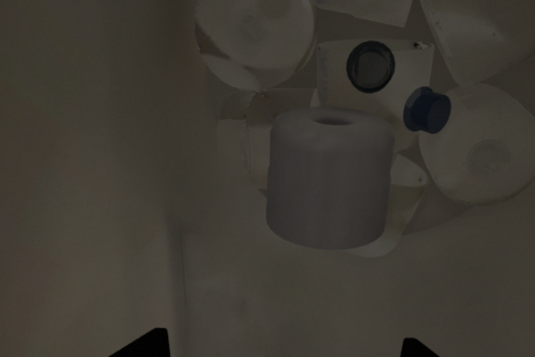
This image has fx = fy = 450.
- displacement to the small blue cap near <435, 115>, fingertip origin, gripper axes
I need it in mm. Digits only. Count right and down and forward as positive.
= (+73, -28, +149)
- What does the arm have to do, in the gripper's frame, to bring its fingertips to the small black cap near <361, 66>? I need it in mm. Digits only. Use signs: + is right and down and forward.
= (+32, -52, +139)
